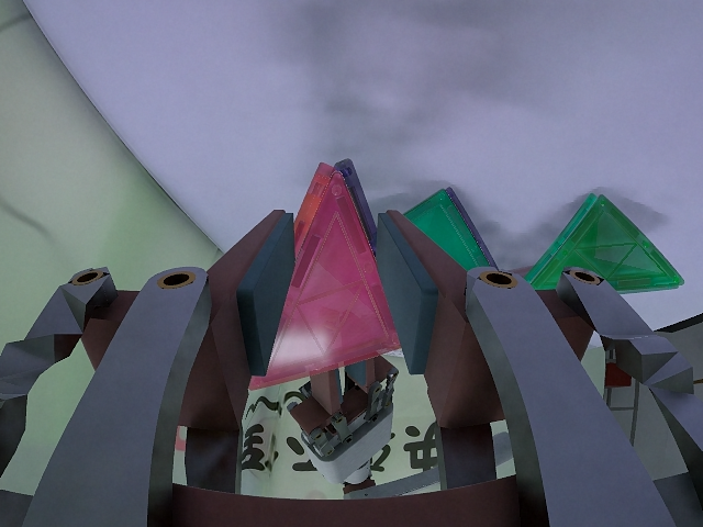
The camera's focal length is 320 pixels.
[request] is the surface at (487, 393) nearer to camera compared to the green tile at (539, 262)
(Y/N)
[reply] Y
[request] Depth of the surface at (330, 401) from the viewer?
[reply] 188 millimeters
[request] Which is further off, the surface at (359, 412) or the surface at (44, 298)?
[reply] the surface at (359, 412)
